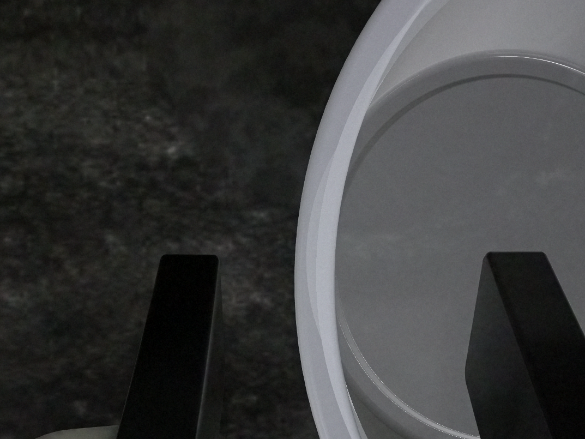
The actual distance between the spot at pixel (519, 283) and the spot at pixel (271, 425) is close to 9.1 cm.
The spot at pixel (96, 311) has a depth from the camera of 16.2 cm.
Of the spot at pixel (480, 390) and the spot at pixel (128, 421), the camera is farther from the spot at pixel (480, 390).
